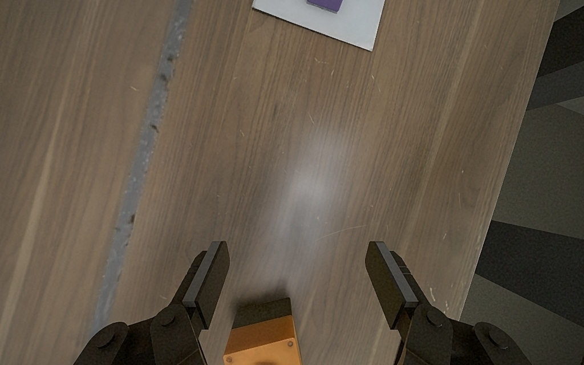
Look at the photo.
Centering the claw on the point at <467, 106> means moving it 24 cm right and 6 cm up.
In camera coordinates, the point at <467, 106> has a depth of 26 cm.
In the wrist camera view, aligning the jaws with the point at <73, 13> takes a move of 25 cm left and 16 cm up.
The distance separating the point at <247, 174> from the fingertips is 14 cm.
Depth-wise, along the approach, the point at <73, 13> lies in front of the fingers by 19 cm.
